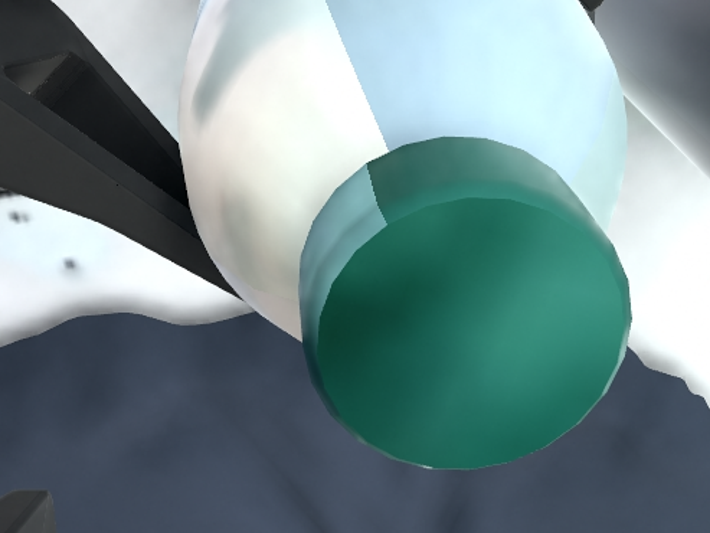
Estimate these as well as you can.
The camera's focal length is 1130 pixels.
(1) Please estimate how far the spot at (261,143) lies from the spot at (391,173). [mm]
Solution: Somewhere around 29 mm.
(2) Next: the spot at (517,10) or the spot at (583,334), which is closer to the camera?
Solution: Closer: the spot at (583,334)
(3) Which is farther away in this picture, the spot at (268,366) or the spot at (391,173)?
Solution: Farther: the spot at (268,366)
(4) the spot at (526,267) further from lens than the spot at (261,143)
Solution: no
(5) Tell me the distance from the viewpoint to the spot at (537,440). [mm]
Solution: Around 121 mm.
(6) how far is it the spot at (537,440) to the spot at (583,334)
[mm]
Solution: Roughly 13 mm.
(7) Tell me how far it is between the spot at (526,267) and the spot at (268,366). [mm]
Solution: roughly 229 mm
